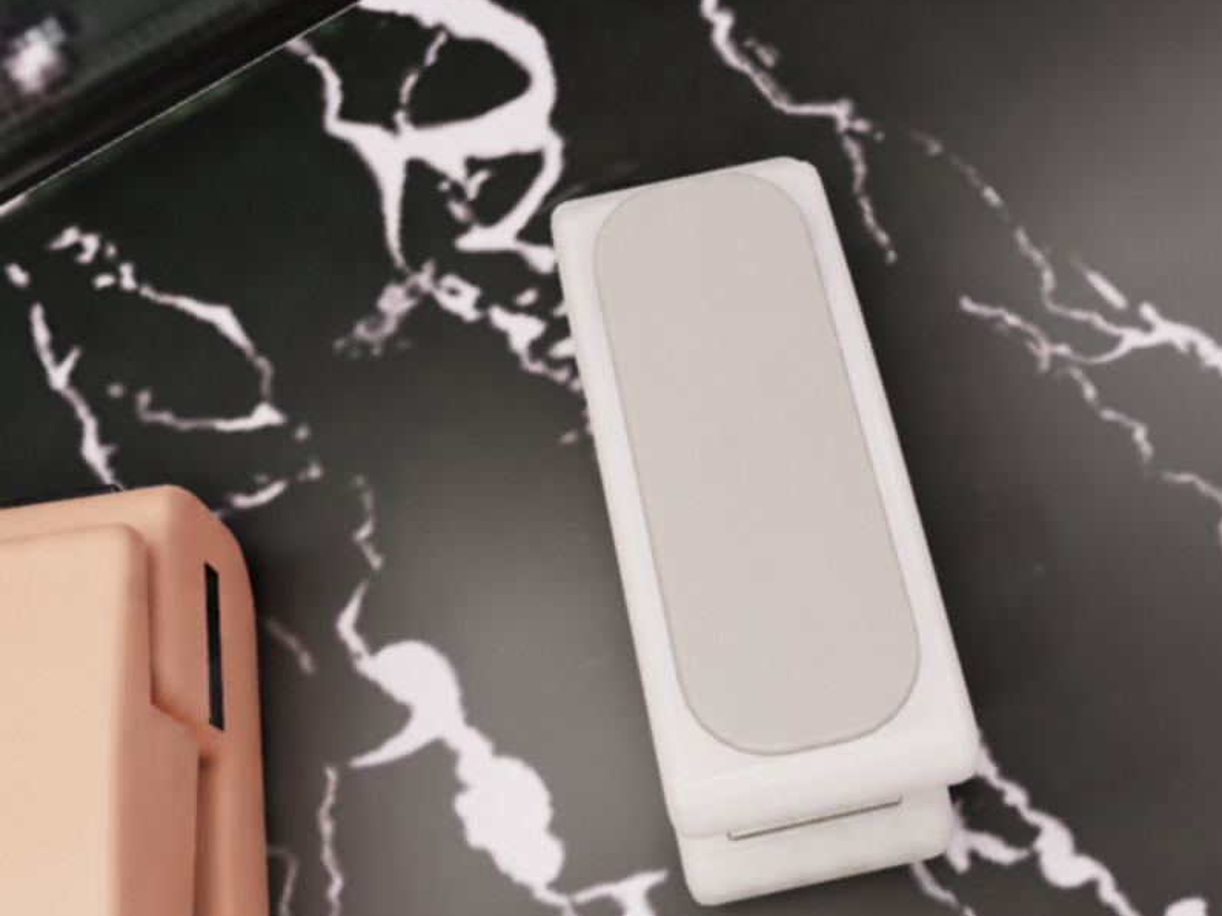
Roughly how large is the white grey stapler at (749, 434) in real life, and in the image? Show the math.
Real span: about 6.5 cm
Opposite edges: (692, 167), (845, 876)
Span in the image = sqrt((845 - 692)^2 + (876 - 167)^2) = 725 px
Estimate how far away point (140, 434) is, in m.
0.19
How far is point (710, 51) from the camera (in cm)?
20.6
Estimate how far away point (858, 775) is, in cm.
13.1
